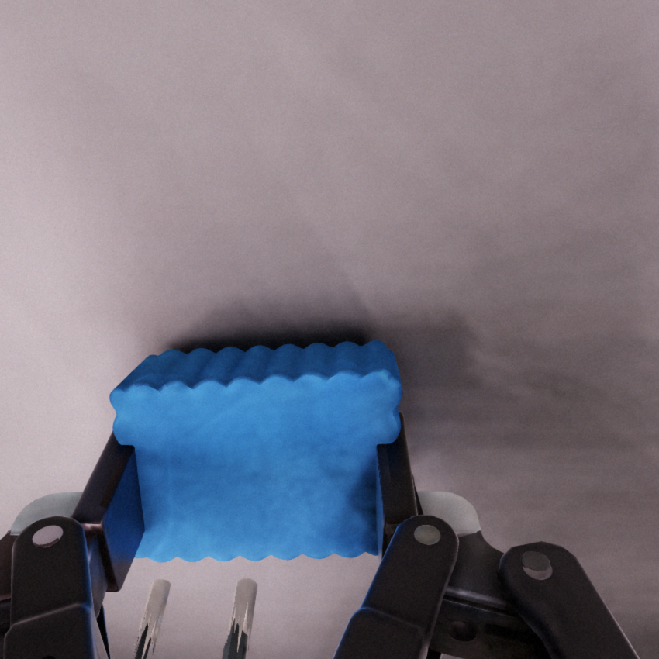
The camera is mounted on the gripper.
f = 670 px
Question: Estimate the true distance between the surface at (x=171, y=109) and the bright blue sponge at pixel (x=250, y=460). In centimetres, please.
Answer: Close to 8.4 centimetres.

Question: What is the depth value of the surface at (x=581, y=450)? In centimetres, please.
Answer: Estimated at 18.6 centimetres.

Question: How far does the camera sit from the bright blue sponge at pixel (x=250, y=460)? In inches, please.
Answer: Depth: 5.9 inches.

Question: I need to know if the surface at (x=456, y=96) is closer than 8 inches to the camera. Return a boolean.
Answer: true

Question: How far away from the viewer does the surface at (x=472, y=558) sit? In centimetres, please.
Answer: That's 12.2 centimetres.

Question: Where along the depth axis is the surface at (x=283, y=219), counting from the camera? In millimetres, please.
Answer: The depth is 167 millimetres.

